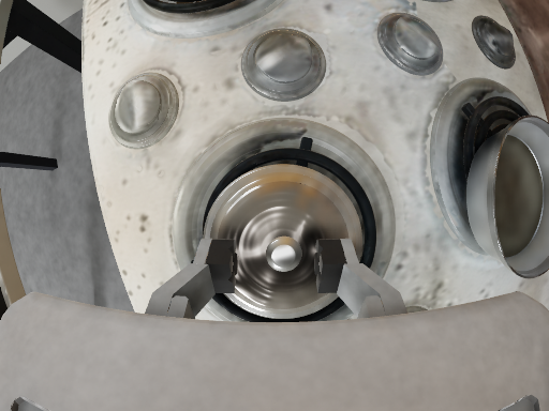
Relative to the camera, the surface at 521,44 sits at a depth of 14.3 cm.
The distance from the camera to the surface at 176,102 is 14.7 cm.
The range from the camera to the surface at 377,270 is 14.6 cm.
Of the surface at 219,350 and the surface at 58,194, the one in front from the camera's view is the surface at 219,350.
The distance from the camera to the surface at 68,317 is 6.2 cm.
